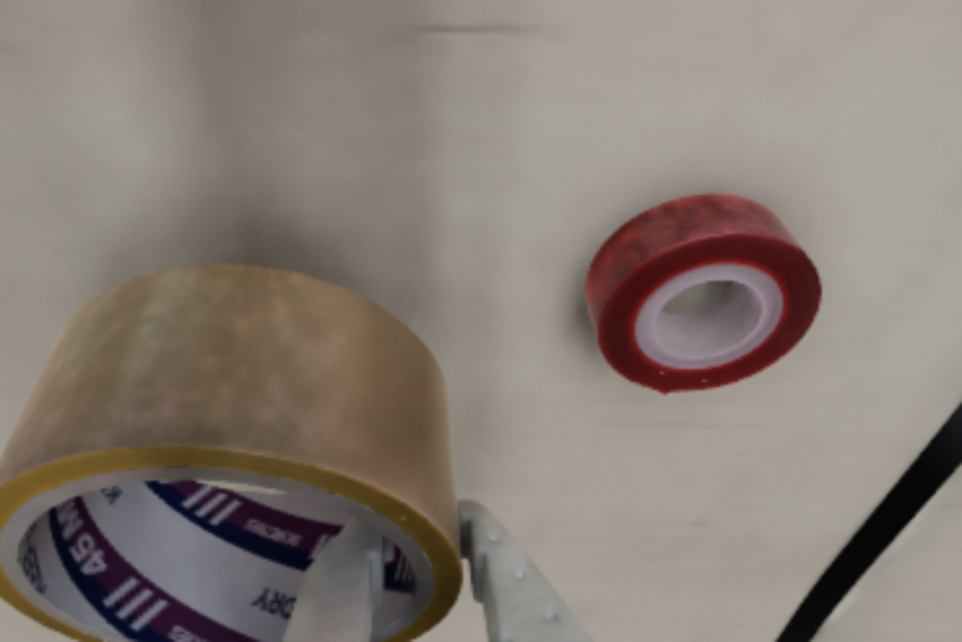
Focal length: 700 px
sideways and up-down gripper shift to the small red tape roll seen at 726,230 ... right 82 millimeters / up 50 millimeters
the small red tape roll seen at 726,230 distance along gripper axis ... 39 millimeters
